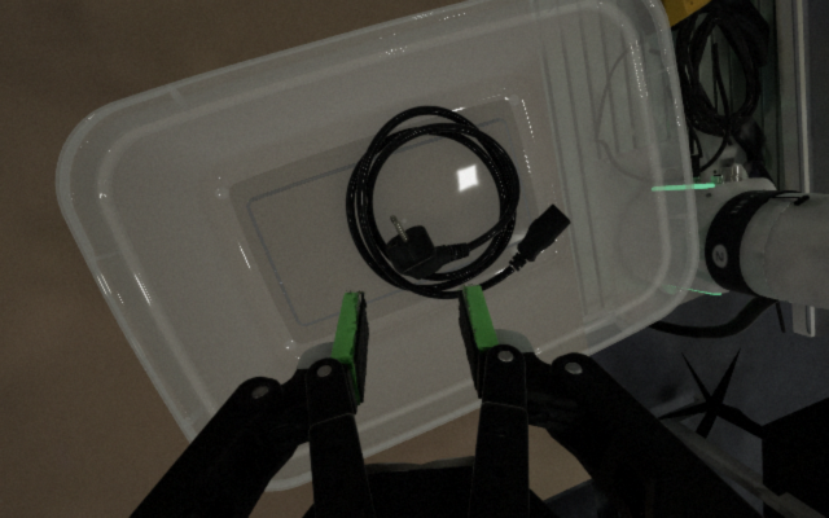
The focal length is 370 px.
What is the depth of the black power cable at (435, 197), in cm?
30.8
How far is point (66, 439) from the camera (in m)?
0.29
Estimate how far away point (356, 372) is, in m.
0.12
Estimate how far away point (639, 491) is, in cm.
9.6
